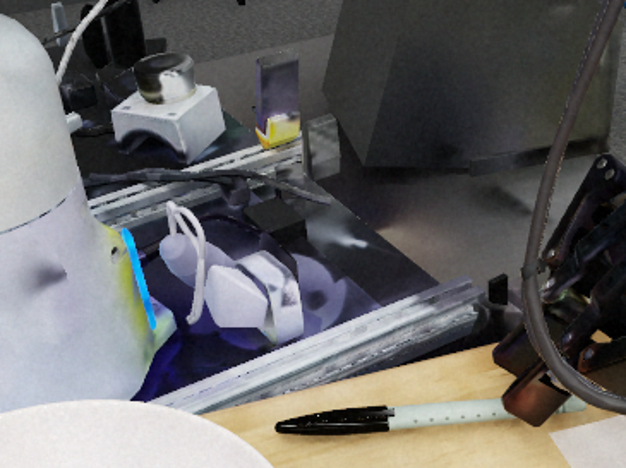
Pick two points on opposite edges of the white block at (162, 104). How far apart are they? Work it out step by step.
Actual size: about 9.1 cm
Edges: (127, 99), (222, 114)
Size in pixels = sqrt((222 - 127)^2 + (114 - 99)^2) = 96 px
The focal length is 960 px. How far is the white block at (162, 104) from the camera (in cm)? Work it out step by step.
Distance = focal length * actual size / size in pixels = 960 * 9.1 / 96 = 91.0 cm
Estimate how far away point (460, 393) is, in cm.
45.2
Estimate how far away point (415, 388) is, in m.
0.46
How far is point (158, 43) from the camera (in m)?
1.13
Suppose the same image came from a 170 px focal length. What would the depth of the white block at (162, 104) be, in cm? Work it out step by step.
Distance = focal length * actual size / size in pixels = 170 * 9.1 / 96 = 16.1 cm
